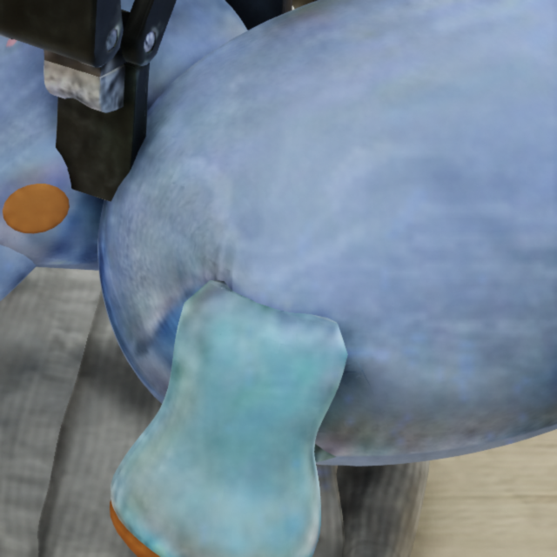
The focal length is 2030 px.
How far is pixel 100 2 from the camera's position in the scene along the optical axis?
44.7 cm

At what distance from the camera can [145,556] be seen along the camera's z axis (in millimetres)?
462

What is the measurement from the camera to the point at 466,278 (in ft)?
1.529

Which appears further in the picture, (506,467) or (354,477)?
(506,467)

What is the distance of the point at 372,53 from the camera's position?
0.485 m

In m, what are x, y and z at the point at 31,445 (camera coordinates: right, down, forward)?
(-0.069, 0.047, 0.572)

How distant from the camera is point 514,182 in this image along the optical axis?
1.540 feet

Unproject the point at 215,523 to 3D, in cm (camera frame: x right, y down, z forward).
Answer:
(-1.4, 5.5, 45.4)

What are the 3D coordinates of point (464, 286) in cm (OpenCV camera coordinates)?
(4.3, 0.2, 46.6)

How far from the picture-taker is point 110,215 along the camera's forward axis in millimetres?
497

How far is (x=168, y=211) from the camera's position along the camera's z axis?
1.561 ft

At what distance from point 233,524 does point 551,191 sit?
0.348 feet

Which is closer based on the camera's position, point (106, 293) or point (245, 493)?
point (245, 493)

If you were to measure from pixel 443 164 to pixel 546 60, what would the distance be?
44mm

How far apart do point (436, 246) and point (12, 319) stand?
0.613 ft

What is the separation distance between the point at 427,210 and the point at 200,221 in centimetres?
5.2

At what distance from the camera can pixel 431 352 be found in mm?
471

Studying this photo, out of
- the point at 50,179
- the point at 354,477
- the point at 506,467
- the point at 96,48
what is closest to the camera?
the point at 96,48

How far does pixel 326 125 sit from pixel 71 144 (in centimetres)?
6.7

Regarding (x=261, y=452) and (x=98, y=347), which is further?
(x=98, y=347)

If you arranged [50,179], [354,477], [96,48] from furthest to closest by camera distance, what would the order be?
[354,477], [50,179], [96,48]

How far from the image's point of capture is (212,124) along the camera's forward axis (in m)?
0.479

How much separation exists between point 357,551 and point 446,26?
0.485 ft
